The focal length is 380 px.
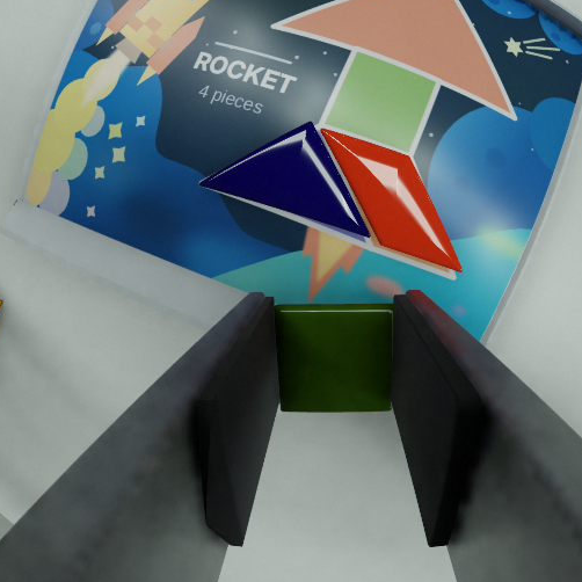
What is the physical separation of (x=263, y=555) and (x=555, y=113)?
0.862ft

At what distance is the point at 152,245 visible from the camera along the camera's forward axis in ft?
0.411

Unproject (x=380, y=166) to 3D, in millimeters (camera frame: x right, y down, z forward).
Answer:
(27, -38, 108)

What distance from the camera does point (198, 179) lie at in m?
0.118

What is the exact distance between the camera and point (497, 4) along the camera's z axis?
9.2cm

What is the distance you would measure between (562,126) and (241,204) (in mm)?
117

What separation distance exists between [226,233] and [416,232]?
61mm

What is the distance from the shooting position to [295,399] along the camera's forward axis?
95mm

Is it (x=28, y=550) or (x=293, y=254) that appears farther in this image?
(x=293, y=254)

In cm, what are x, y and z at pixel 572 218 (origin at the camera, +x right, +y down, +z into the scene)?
(12.0, -3.1, 12.8)

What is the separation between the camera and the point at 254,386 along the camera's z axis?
6.7 centimetres

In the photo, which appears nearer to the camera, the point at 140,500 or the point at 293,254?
the point at 140,500

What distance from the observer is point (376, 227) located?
11.3cm

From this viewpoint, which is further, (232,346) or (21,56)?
(21,56)

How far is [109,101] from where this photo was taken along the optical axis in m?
0.116

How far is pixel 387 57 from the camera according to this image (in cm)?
10.3

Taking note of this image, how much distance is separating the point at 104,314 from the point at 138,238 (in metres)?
0.053
